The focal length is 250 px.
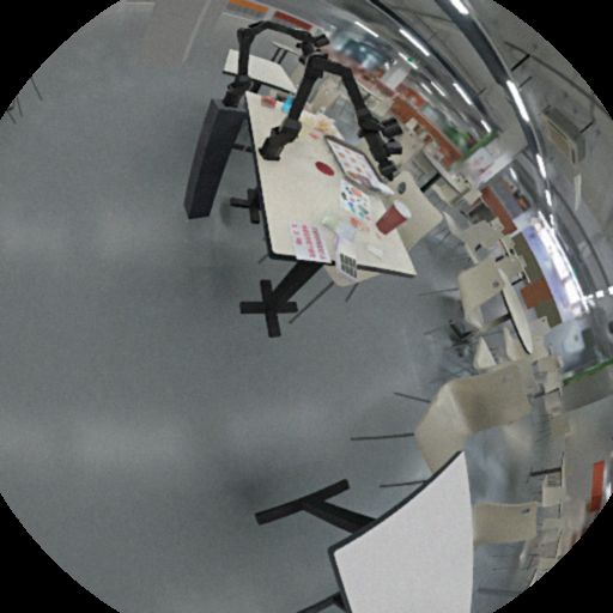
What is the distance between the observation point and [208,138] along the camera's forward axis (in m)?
0.897

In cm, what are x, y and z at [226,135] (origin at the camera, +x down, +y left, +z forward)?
(-80.6, 37.6, 93.3)

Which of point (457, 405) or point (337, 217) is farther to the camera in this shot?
point (457, 405)

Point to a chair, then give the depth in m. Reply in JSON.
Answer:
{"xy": [466, 406], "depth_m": 1.174}

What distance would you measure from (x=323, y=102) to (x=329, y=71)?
1696 millimetres

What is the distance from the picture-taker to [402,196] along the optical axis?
1.177 meters

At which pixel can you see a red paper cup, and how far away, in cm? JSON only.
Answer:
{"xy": [390, 217], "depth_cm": 81.0}

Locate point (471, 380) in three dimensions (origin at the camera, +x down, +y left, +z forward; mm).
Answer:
(410, -916, 1124)

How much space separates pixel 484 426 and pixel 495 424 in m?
0.076

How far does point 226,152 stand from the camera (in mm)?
1033

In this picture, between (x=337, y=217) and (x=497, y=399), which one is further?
(x=497, y=399)

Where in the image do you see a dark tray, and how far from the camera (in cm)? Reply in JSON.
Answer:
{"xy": [332, 137], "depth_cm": 108.9}

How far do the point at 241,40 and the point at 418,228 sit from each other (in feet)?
3.988

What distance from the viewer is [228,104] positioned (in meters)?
0.799

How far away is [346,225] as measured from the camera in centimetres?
75.7

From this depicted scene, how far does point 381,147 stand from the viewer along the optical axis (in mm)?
693

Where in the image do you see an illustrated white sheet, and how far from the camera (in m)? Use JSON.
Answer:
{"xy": [354, 196], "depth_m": 0.897}

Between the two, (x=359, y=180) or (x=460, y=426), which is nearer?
(x=359, y=180)

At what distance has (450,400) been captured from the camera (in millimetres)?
1202

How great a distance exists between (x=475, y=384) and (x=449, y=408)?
207 mm

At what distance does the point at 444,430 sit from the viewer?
1.073 meters
